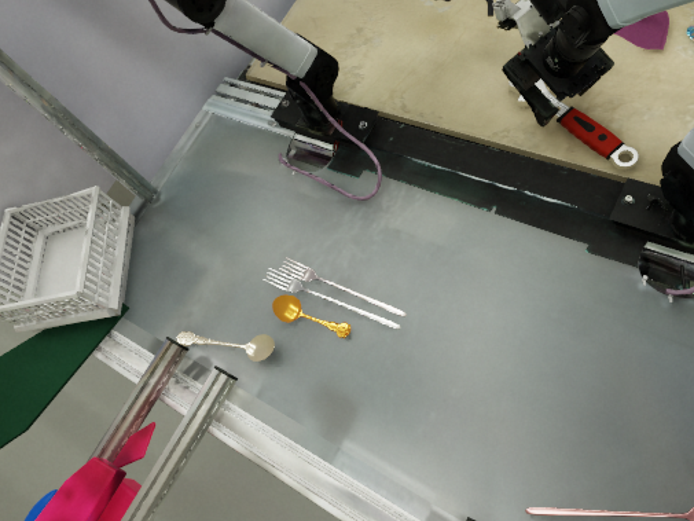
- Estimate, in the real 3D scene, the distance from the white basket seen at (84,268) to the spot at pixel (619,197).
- 0.821 m
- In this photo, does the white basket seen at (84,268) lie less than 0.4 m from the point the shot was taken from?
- no
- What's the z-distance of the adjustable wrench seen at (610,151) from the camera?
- 0.857 m
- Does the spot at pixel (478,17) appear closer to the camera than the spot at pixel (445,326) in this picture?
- no
